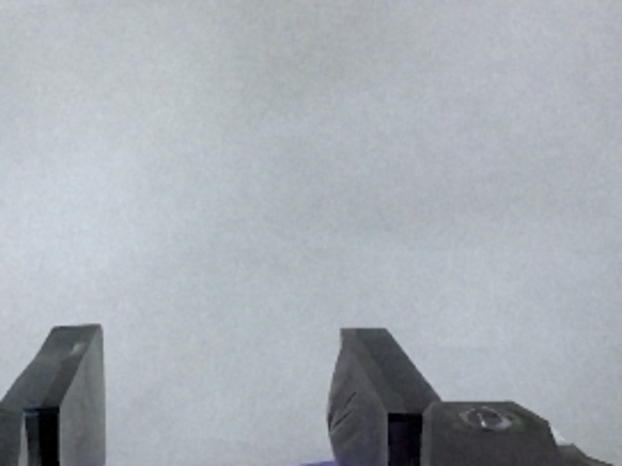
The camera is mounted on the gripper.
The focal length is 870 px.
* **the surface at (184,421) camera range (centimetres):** 23.0
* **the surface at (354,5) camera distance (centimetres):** 29.1
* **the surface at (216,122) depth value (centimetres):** 27.1
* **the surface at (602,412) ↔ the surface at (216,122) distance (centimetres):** 13.7
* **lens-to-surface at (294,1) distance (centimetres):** 29.2
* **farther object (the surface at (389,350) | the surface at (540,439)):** surface at (389,350)
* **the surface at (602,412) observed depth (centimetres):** 23.3
